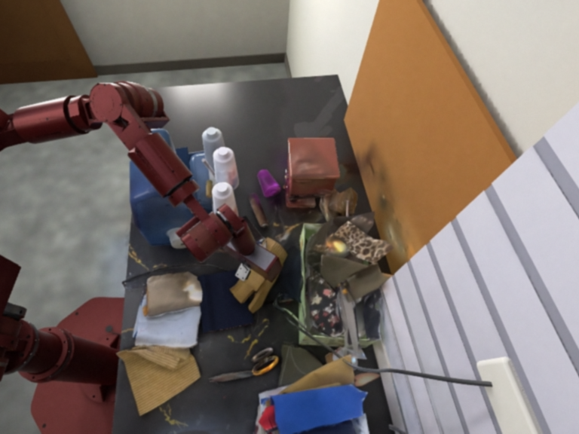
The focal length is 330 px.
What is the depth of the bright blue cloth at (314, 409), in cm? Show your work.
True span ≈ 17.5 cm
Opposite edges: (275, 415), (362, 402)
Apparent span = √((362 − 275)² + (415 − 402)²) = 88 px
Distance from the camera = focal length × true span / apparent span = 330 × 17.5 / 88 = 65.6 cm
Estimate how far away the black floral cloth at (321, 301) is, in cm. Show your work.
True span ≈ 15.2 cm
Opposite edges: (315, 273), (329, 335)
Apparent span = √((329 − 315)² + (335 − 273)²) = 64 px
Distance from the camera = focal length × true span / apparent span = 330 × 15.2 / 64 = 78.4 cm
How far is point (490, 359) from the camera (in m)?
0.421
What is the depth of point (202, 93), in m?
1.303
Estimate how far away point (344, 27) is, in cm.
123.3
